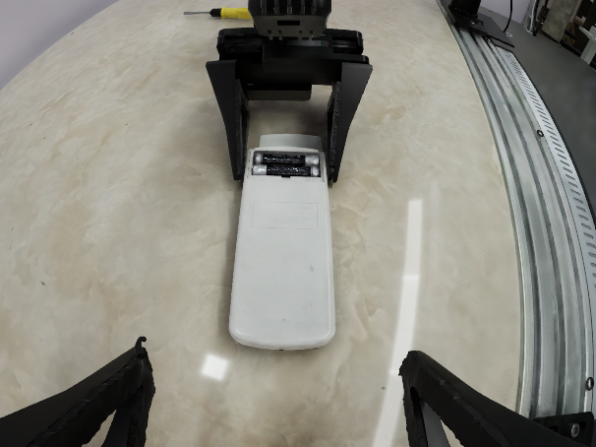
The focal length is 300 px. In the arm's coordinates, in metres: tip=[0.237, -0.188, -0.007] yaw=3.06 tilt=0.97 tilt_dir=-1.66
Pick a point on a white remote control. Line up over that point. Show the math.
White remote control: pixel (285, 256)
Going straight down, the gripper lands at: (276, 375)
Error right in the picture ≈ 0.003 m
Error up in the picture ≈ 0.060 m
Picture right, in the arm's axes = (cos(yaw), sin(yaw)) = (cos(3.06), sin(3.06)) = (-0.997, 0.082)
Picture up, in the arm's axes = (-sin(yaw), cos(yaw)) = (-0.082, -0.997)
Move = error right × picture right + error up × picture up = 0.003 × (-0.997, 0.082) + 0.060 × (-0.082, -0.997) = (-0.008, -0.060) m
Goal = tip + move = (0.237, -0.188) + (-0.008, -0.060) = (0.229, -0.248) m
Distance to move = √((-0.008)² + (-0.060)²) = 0.061 m
Lined up before moving (within 0.02 m)? 0.061 ≥ 0.02, so no
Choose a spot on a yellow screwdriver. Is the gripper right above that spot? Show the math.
Yellow screwdriver: pixel (237, 13)
Going straight down, the gripper lands at: (276, 375)
Error right in the picture ≈ -0.069 m
Error up in the picture ≈ 0.431 m
Picture right, in the arm's axes = (cos(yaw), sin(yaw)) = (cos(3.06), sin(3.06)) = (-0.997, 0.082)
Picture up, in the arm's axes = (-sin(yaw), cos(yaw)) = (-0.082, -0.997)
Move = error right × picture right + error up × picture up = -0.069 × (-0.997, 0.082) + 0.431 × (-0.082, -0.997) = (0.033, -0.435) m
Goal = tip + move = (0.237, -0.188) + (0.033, -0.435) = (0.270, -0.623) m
Distance to move = √(0.033² + (-0.435)²) = 0.436 m
Lined up (within 0.02 m)? 0.436 ≥ 0.02, so no
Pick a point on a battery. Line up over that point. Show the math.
Battery: pixel (285, 169)
Going straight down, the gripper lands at: (276, 375)
Error right in the picture ≈ 0.003 m
Error up in the picture ≈ 0.123 m
Picture right, in the arm's axes = (cos(yaw), sin(yaw)) = (cos(3.06), sin(3.06)) = (-0.997, 0.082)
Picture up, in the arm's axes = (-sin(yaw), cos(yaw)) = (-0.082, -0.997)
Move = error right × picture right + error up × picture up = 0.003 × (-0.997, 0.082) + 0.123 × (-0.082, -0.997) = (-0.013, -0.122) m
Goal = tip + move = (0.237, -0.188) + (-0.013, -0.122) = (0.224, -0.310) m
Distance to move = √((-0.013)² + (-0.122)²) = 0.123 m
Lined up before moving (within 0.02 m)? 0.123 ≥ 0.02, so no
